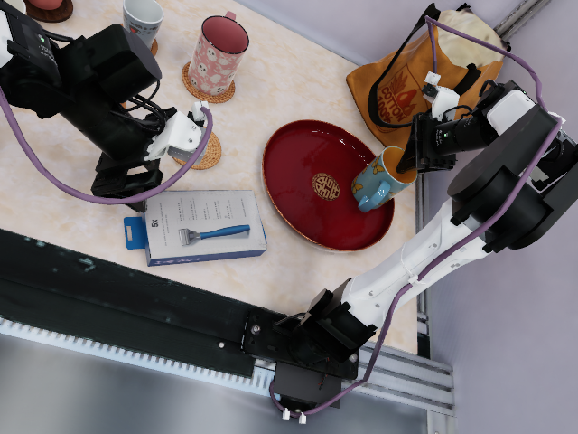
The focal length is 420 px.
| depth at the woven tan coaster located at (223,96) | 85.3 cm |
| 3D dist the woven tan coaster located at (223,96) to the light blue cup located at (364,187) | 33.8 cm |
| the red round tray located at (291,170) to the pink cup located at (211,61) straight line | 25.0 cm |
| distance camera to the light blue cup located at (364,187) | 85.4 cm |
| depth at the red round tray located at (291,170) | 84.8 cm |
| viewer distance to the spot at (352,45) | 110.5 cm |
